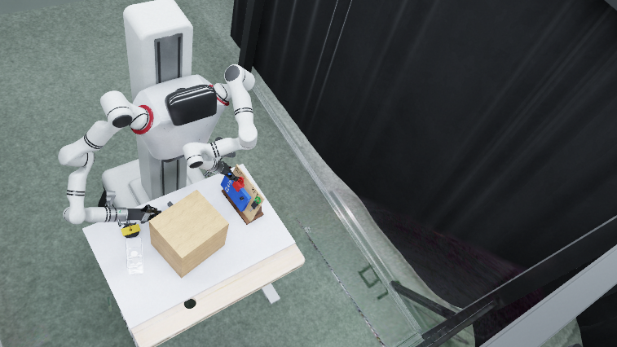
Q: Tell me the distance from the camera to the wooden box seen at column 171, row 232. I need it in metres.
A: 1.84
Q: Compute the depth of the surface at column 563, row 302 in camera coordinates. I need it in metres.
A: 0.67
Q: Which is further off, the surface at column 192, row 113 or the folder seen at column 242, row 196?
A: folder seen at column 242, row 196
Q: Estimate depth: the board seen at column 253, row 216. I need it in metres.
A: 2.14
Q: Estimate, in the real 3D scene, the distance from the board seen at column 253, row 216 to the folder seen at column 242, row 196. I need it in metres.
A: 0.11
Q: How far is the surface at column 538, row 312 from where the picture was taken? I need it in metres.
A: 0.65
